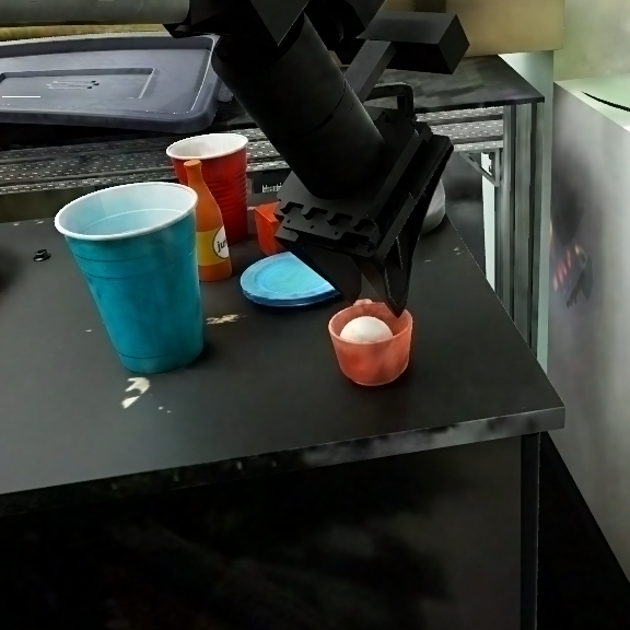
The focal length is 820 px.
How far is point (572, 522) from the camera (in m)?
1.48
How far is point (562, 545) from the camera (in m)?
1.43
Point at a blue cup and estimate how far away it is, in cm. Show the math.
Pixel: (160, 299)
Edge pixels: (125, 184), (132, 371)
Size in pixels = sqrt((132 - 125)**2 + (371 - 184)**2) = 187 px
Actual size ~ 14.1 cm
Distance = focal length * actual size / size in pixels = 820 * 14.1 / 187 = 61.8 cm
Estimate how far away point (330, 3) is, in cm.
44.1
